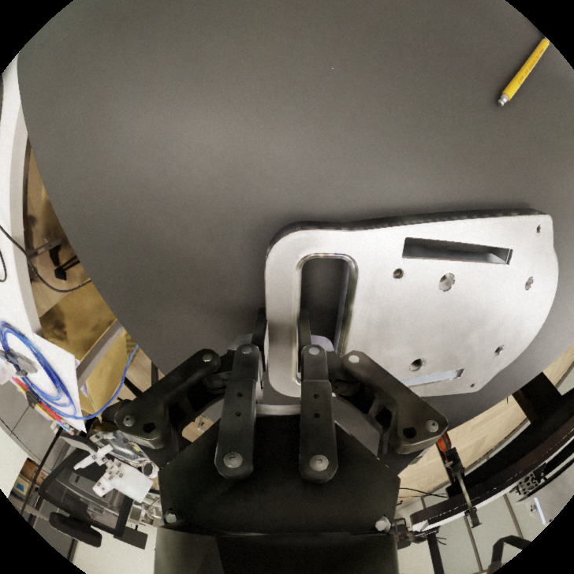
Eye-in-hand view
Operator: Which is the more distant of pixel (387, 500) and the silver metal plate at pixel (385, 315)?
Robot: The silver metal plate at pixel (385, 315)
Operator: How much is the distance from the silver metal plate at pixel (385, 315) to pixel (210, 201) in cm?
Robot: About 12.4 cm
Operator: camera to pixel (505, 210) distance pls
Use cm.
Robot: About 12.0 cm
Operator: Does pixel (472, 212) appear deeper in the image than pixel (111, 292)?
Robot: Nope
